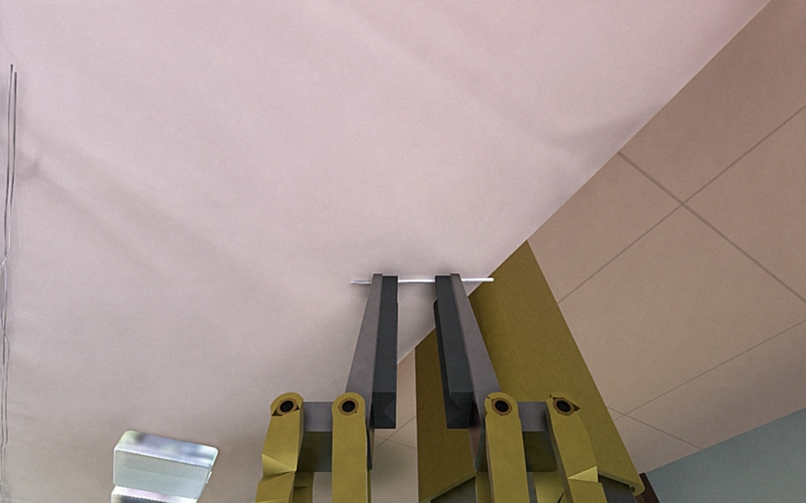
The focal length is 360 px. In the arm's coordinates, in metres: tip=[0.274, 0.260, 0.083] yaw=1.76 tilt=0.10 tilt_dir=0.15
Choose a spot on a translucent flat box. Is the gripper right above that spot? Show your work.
Translucent flat box: at (150, 454)
Spot straight below the gripper: (415, 288)
Gap right in the image: about -0.191 m
Gap up in the image: about -0.154 m
Image right, in the arm's axes = (cos(yaw), sin(yaw)) = (cos(1.76), sin(1.76)) = (-0.188, 0.982)
Image up, in the arm's axes = (-sin(yaw), cos(yaw)) = (-0.982, -0.188)
Move = gap right * image right + gap up * image up = -0.191 * (-0.188, 0.982) + (-0.154) * (-0.982, -0.188) = (0.187, -0.159) m
Goal = tip + move = (0.274, 0.260) + (0.187, -0.159) = (0.461, 0.101) m
Length of the move = sqrt(0.187^2 + (-0.159)^2) = 0.245 m
Lined up (within 0.02 m)? 0.245 >= 0.02, so no
